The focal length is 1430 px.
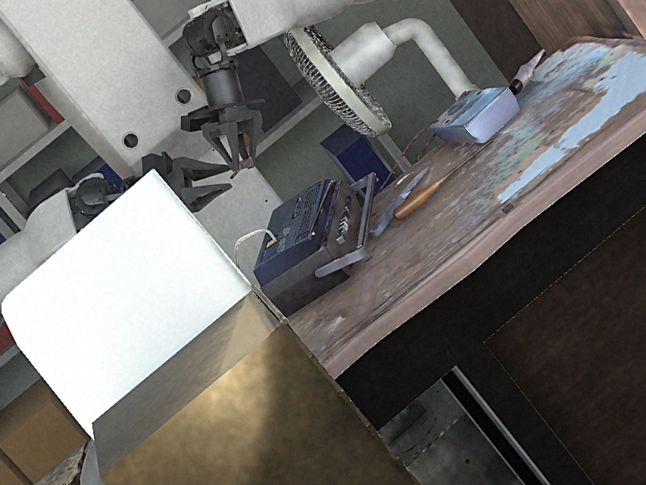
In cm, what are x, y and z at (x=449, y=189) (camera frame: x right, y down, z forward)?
(18.5, -7.7, 208.8)

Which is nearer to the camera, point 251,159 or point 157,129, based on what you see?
point 251,159

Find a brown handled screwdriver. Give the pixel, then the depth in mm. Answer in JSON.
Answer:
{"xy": [416, 201], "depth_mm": 2094}

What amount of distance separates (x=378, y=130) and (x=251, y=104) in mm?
482

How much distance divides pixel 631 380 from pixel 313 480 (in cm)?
63.0

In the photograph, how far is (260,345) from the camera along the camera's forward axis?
4.983 feet

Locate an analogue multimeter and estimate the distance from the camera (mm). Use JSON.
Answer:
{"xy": [492, 104], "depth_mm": 2153}

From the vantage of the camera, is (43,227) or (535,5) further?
(535,5)

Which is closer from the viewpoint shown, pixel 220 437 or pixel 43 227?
pixel 220 437

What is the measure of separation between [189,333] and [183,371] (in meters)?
0.146

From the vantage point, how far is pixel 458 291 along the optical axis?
6.214 ft

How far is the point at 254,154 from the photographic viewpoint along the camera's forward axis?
225.4cm

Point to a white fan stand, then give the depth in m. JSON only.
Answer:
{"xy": [437, 59], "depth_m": 2.748}

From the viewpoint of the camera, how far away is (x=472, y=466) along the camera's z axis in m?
2.650

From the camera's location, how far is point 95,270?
1736 mm

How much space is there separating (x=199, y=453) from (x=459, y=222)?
59.4cm

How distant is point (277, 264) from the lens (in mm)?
2052

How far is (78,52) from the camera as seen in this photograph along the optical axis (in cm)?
240.1

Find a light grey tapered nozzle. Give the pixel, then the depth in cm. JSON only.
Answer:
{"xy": [519, 79], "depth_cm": 223.6}

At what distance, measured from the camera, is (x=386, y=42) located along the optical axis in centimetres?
268.9

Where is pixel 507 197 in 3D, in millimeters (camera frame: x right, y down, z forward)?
(247, -60, 1907)
